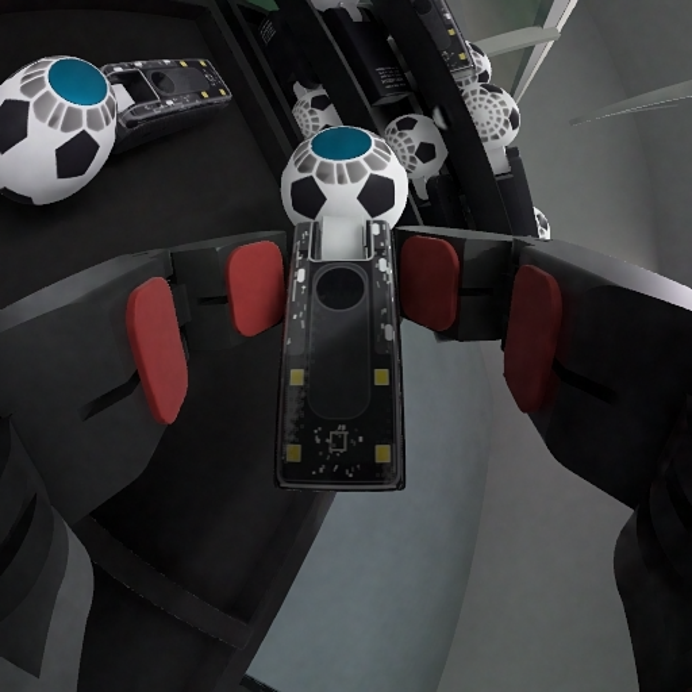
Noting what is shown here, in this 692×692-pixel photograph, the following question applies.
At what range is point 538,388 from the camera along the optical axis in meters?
0.069

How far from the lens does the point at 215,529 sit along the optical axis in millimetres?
168

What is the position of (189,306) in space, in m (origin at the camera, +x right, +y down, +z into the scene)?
(-0.057, -0.014, 0.117)

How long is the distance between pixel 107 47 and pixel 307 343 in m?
0.247

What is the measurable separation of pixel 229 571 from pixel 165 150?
10.31 inches

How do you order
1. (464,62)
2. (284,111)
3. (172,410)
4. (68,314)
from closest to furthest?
(68,314) → (172,410) → (464,62) → (284,111)

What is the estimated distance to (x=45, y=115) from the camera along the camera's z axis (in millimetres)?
67

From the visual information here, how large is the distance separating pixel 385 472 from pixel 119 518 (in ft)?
0.417

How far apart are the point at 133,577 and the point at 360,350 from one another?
0.448 ft

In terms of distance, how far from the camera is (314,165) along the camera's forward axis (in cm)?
13.8

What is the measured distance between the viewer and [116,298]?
59 millimetres

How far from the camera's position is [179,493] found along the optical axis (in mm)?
156

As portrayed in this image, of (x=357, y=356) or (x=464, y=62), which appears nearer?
(x=357, y=356)

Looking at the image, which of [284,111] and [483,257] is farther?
[284,111]

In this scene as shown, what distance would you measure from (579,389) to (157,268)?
0.337 feet

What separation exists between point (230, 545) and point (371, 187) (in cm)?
20.5

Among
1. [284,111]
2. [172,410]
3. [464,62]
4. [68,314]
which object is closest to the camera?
[68,314]

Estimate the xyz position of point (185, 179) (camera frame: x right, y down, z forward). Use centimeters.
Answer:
(-10.4, -10.8, 19.1)

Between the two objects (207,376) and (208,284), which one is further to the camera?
(207,376)

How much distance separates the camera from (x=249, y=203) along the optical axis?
240 mm

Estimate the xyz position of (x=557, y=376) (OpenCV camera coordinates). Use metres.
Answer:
(0.044, 0.006, 0.063)

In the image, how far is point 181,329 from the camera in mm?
122

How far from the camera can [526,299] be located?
0.250 feet
